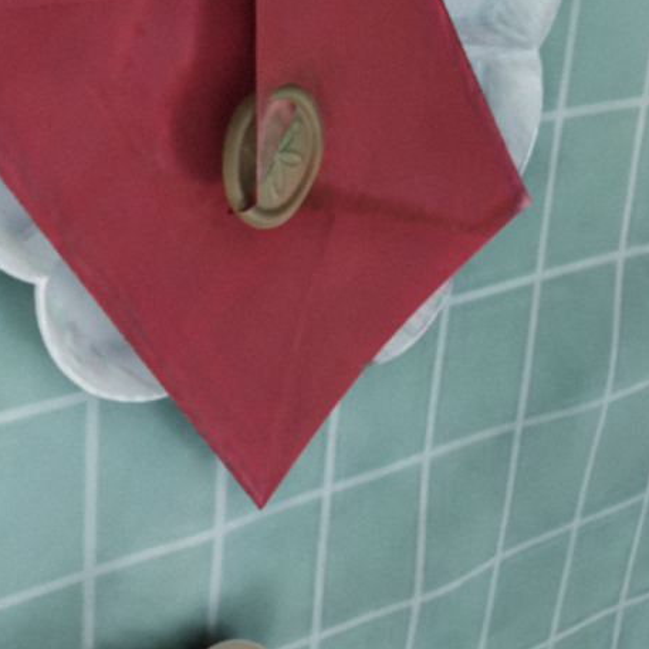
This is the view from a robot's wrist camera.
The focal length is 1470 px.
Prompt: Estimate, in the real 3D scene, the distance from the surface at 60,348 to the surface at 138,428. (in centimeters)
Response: 4.2 centimeters

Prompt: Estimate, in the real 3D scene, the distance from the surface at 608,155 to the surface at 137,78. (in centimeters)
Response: 19.2 centimeters

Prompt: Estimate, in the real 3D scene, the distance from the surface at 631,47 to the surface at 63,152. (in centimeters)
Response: 20.7 centimeters

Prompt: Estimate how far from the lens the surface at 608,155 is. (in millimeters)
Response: 443 millimeters

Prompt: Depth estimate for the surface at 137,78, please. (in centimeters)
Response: 29.5 centimeters

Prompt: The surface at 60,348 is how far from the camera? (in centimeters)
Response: 31.4 centimeters

